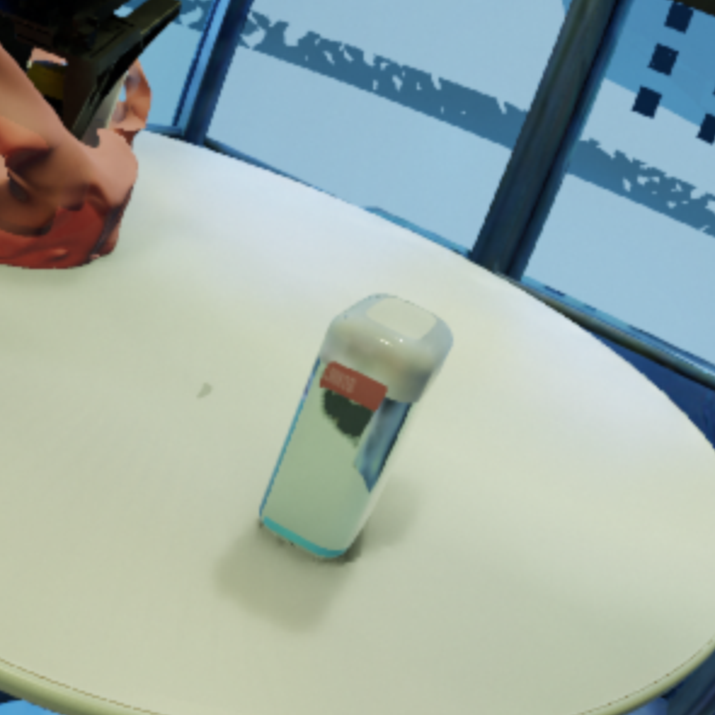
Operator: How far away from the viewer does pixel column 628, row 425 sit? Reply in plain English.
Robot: From the viewpoint of this photo, pixel column 628, row 425 is 571 mm away.
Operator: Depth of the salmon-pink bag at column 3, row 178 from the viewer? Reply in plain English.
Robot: The salmon-pink bag at column 3, row 178 appears at a camera distance of 358 mm.
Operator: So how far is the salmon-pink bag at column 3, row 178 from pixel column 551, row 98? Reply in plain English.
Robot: The segment joining the salmon-pink bag at column 3, row 178 and pixel column 551, row 98 has a length of 1305 mm.
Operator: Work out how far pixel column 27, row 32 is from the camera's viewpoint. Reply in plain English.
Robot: From the lens, pixel column 27, row 32 is about 345 mm away.
